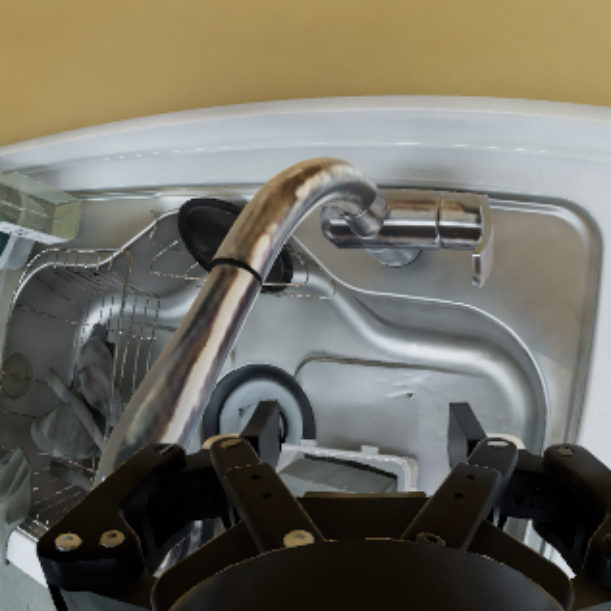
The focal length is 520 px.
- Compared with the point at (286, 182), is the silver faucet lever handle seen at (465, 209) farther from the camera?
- Yes.
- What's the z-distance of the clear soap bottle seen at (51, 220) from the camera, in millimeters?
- Maybe 645mm.
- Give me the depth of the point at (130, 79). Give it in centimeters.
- 49.0cm or so.
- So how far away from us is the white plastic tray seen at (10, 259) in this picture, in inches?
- Roughly 27.5in from the viewpoint.
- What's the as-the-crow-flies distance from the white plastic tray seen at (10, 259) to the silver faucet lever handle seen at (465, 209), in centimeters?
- It comes to 64.7cm.
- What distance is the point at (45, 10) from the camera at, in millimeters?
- Roughly 371mm.
